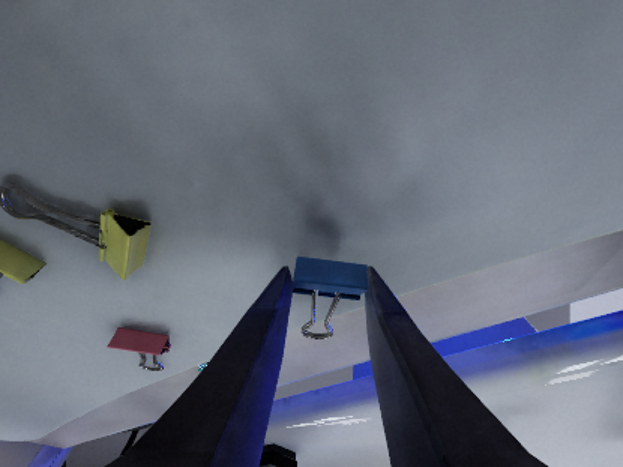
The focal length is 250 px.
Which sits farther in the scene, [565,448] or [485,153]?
[565,448]

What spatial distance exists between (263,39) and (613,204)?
13.5 centimetres

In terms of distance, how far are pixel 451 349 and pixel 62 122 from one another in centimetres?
59.5

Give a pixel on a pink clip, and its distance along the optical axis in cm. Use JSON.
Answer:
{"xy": [129, 335], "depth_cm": 14.6}

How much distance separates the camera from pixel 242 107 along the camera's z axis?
79 mm

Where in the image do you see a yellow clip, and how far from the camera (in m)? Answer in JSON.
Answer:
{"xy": [128, 251], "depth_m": 0.101}

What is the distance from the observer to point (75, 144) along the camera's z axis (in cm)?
9.0

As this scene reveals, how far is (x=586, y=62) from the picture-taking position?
0.064m

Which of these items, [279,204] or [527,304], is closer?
[279,204]

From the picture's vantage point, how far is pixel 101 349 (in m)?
0.166

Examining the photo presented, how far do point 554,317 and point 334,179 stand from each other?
1917 millimetres

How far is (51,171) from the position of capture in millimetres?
96

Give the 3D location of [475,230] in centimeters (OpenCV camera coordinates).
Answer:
(6.8, -0.1, 9.7)

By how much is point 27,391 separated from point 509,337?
637mm

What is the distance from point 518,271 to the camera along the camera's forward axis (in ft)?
0.594

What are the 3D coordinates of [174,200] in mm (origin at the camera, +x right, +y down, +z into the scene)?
(-50, -12, 99)

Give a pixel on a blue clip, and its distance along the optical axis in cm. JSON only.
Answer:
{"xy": [355, 275], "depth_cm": 8.7}

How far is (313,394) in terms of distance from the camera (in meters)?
0.375

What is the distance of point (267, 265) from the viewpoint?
0.379ft

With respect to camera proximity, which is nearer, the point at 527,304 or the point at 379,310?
the point at 379,310
